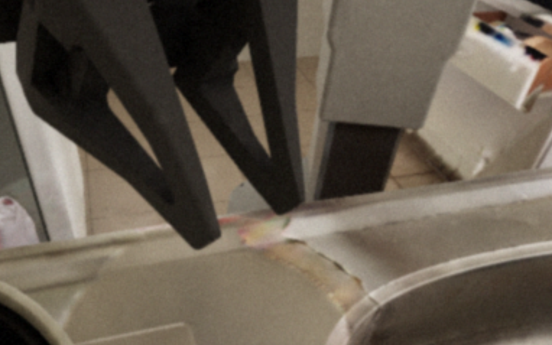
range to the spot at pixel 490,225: 431 mm.
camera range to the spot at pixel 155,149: 125 mm.
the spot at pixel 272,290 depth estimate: 343 mm.
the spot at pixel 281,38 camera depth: 148 mm.
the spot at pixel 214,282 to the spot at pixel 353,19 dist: 458 mm.
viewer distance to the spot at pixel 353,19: 669 mm.
